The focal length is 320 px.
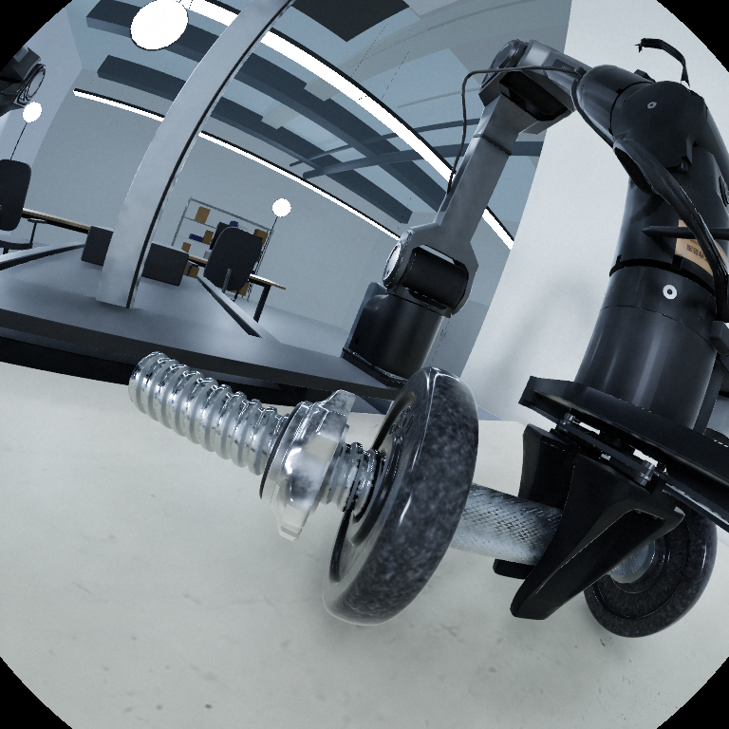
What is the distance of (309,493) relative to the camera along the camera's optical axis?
0.081m

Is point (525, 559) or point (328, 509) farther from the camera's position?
point (328, 509)

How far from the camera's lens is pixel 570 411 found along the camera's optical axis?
127mm

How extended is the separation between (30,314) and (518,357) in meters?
0.835

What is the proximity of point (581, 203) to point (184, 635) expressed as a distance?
37.98 inches

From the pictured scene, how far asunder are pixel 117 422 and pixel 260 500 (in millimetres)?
93

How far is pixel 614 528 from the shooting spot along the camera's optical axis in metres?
0.085

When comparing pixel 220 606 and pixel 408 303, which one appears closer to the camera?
pixel 220 606

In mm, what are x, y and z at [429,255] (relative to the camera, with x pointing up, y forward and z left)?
(123, 345, -74)

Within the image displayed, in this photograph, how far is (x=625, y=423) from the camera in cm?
7.4

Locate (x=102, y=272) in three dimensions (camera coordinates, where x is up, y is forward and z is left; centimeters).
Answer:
(7.8, 20.3, 22.3)

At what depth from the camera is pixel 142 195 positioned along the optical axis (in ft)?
0.656

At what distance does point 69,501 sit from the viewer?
0.079 m

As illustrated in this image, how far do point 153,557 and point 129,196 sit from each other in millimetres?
266

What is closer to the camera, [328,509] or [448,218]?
[328,509]

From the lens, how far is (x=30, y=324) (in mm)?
122

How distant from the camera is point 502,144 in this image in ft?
0.935
